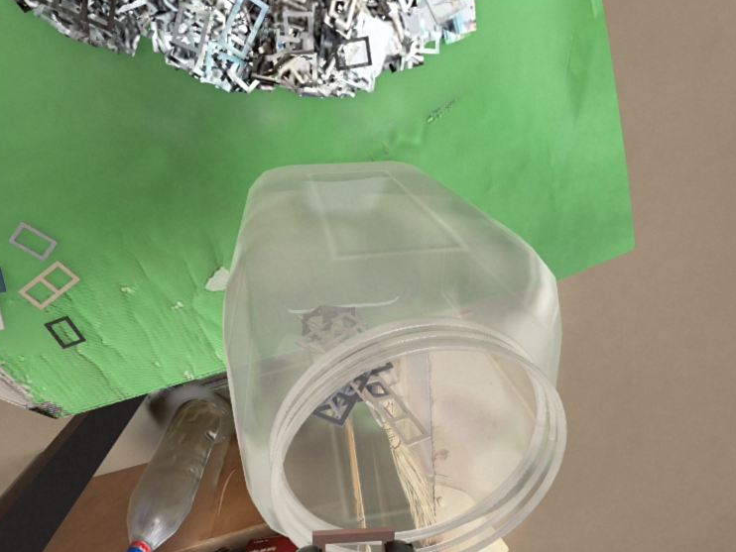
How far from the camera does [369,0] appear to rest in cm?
23.8

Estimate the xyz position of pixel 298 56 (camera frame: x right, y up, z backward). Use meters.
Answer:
(-0.036, 0.113, -0.236)

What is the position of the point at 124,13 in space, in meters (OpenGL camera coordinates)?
(-0.115, 0.124, -0.216)

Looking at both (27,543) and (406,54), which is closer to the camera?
(406,54)

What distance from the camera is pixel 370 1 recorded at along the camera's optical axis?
0.781ft

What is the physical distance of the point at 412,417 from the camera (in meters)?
0.193

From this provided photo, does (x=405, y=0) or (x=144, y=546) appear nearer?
(x=405, y=0)

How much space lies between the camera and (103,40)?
0.220 m

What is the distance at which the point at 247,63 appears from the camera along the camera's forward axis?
23.6cm

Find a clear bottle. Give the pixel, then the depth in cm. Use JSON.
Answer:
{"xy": [186, 459], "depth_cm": 69.0}

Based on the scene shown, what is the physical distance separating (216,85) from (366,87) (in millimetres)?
79

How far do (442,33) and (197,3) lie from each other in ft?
0.412

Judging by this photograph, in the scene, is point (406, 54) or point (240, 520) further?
point (240, 520)

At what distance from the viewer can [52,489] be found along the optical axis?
426 millimetres

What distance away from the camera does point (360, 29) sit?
23.5 centimetres

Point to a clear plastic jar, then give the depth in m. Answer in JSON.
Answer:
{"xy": [463, 436], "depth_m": 0.204}

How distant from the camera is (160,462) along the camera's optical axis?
67.2cm

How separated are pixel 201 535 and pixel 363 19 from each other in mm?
711

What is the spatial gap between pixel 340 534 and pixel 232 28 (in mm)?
231
